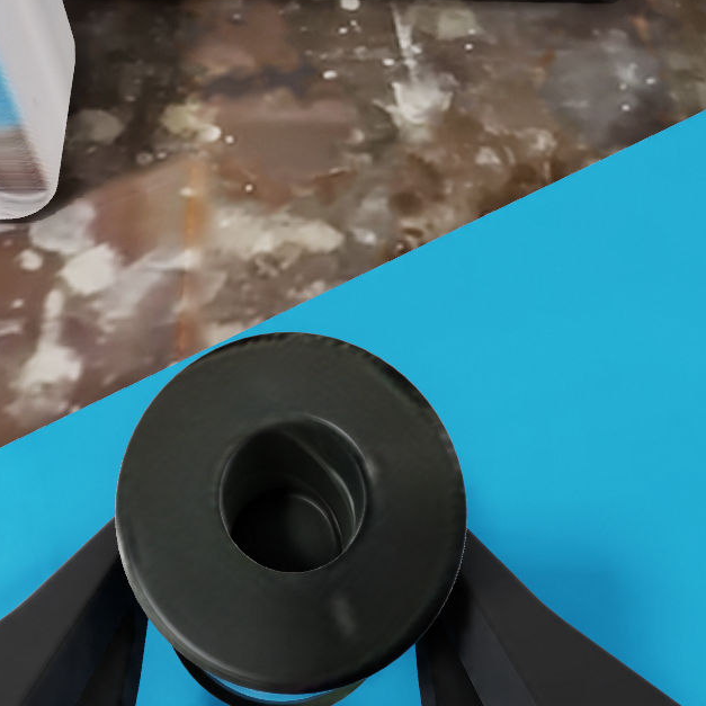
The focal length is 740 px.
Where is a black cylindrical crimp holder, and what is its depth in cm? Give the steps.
Location: (305, 586)
Edge pixels: (183, 368), (398, 658)
Apparent size = sqrt((398 - 183)^2 + (658 - 368)^2) = 361 px
Physical size ≈ 3.8 cm
Distance from the camera = focal length * physical size / apparent size = 740 * 3.8 / 361 = 7.8 cm
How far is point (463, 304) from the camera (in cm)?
18.9
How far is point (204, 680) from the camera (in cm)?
12.3
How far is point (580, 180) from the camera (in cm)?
20.7
